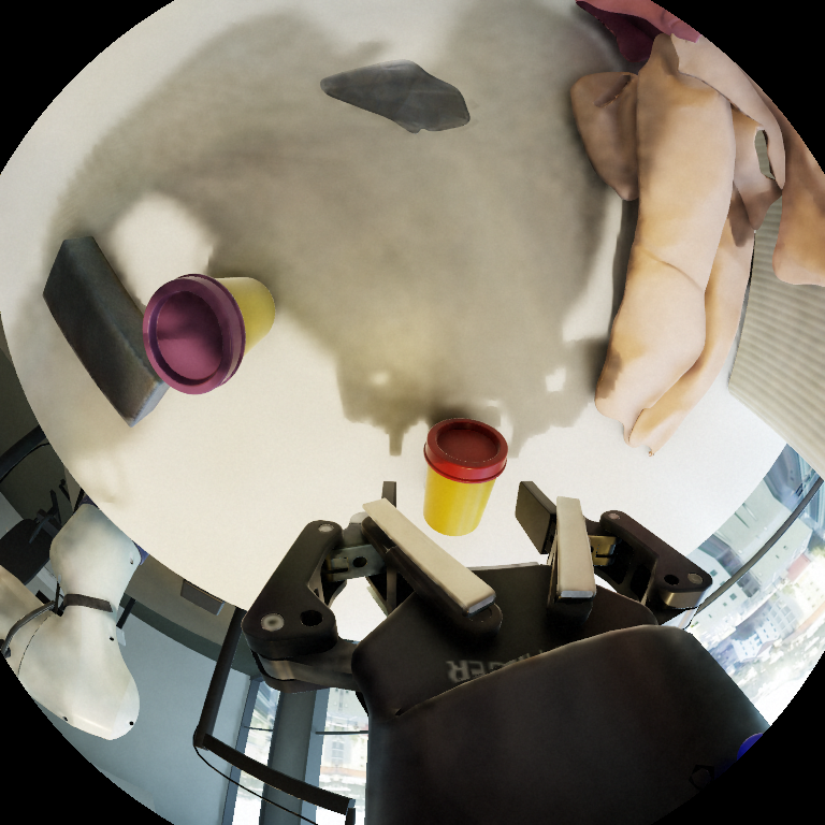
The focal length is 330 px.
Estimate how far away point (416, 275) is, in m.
0.148
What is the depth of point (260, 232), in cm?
13.4
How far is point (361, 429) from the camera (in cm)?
18.6
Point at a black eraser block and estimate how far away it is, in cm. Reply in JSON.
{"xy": [88, 315], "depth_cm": 11.9}
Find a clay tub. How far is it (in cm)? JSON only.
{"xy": [473, 457], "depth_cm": 15.9}
